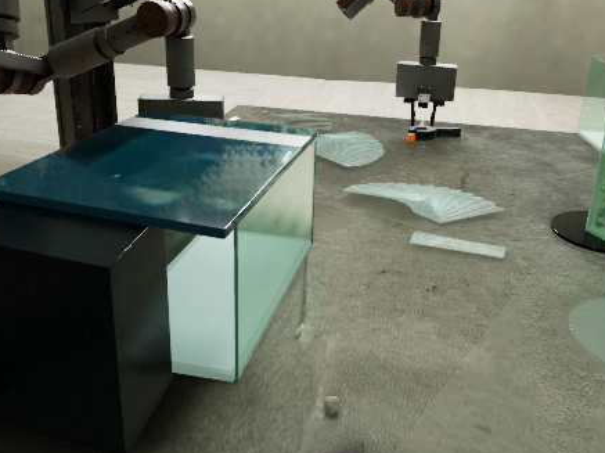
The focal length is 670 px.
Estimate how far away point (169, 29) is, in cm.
104.8
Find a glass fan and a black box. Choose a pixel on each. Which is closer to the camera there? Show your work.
Glass fan: at (362, 150), depth ≈ 147.7 cm
Black box: at (82, 279), depth ≈ 53.4 cm
Comparison: 53.4 < 147.7
Closer: black box
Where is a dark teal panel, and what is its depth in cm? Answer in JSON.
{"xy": [201, 186], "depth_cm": 67.4}
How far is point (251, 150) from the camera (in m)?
0.798
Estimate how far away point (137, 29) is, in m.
1.059
